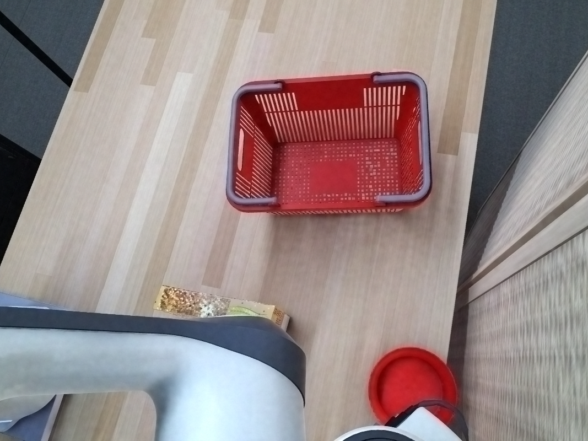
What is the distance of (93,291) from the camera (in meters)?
0.800

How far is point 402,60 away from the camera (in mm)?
832

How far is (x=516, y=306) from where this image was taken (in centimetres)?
48.8

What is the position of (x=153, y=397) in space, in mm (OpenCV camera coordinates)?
(-89, 112, 304)

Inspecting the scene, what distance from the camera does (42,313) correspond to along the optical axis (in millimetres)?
240

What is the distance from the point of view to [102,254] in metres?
0.817

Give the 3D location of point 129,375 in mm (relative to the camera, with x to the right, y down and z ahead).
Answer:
(-90, 85, 264)

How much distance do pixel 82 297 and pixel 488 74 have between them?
4.842 feet

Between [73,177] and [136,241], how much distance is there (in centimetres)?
18.4

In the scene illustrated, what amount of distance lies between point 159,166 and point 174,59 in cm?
21.9

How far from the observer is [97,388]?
0.894ft

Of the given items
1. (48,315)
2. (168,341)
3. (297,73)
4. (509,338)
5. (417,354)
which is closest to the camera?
(48,315)

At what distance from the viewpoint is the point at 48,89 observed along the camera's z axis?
1.933 m

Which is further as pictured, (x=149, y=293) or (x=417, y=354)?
(x=149, y=293)

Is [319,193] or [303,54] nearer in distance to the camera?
[319,193]

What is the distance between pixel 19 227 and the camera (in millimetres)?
859

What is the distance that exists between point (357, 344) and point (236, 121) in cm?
37.3

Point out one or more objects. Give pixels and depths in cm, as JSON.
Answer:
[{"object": "red basket", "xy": [326, 89], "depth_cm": 70.0}]
